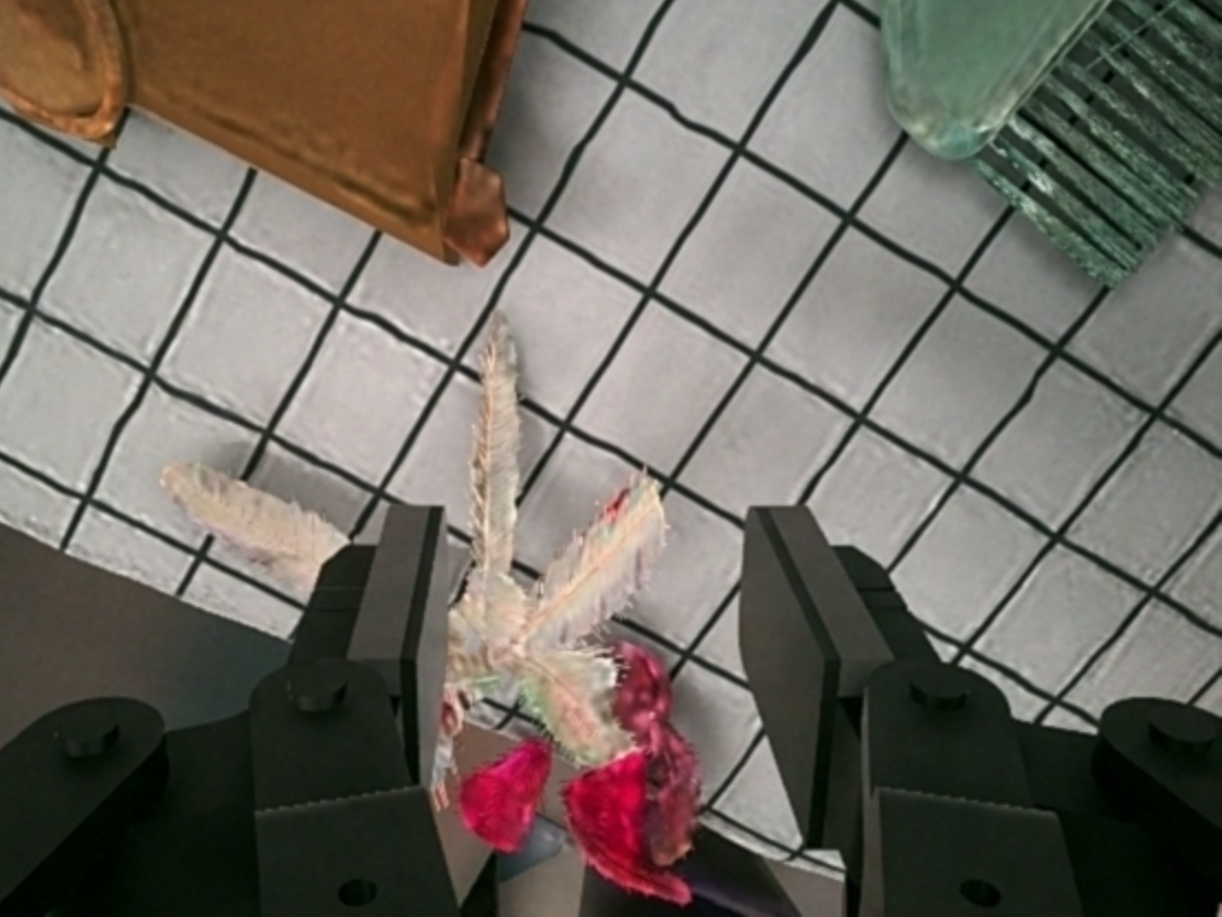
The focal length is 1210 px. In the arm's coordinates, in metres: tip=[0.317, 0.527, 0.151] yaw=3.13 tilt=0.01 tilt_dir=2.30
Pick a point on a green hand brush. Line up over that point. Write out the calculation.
Green hand brush: at (983, 5)
Spot straight below the gripper: (547, 218)
Gap right in the image ~ 0.112 m
Gap up in the image ~ 0.058 m
Image right, in the arm's axes = (cos(yaw), sin(yaw)) = (cos(3.13), sin(3.13)) = (-1.000, 0.012)
Image up, in the arm's axes = (-sin(yaw), cos(yaw)) = (-0.012, -1.000)
Move = gap right * image right + gap up * image up = 0.112 * (-1.000, 0.012) + 0.058 * (-0.012, -1.000) = (-0.113, -0.057) m
Target = tip + move = (0.317, 0.527) + (-0.113, -0.057) = (0.204, 0.470) m
Length of the move = sqrt((-0.113)**2 + (-0.057)**2) = 0.127 m
Lined up before the move (within 0.02 m)? 0.127 >= 0.02, so no
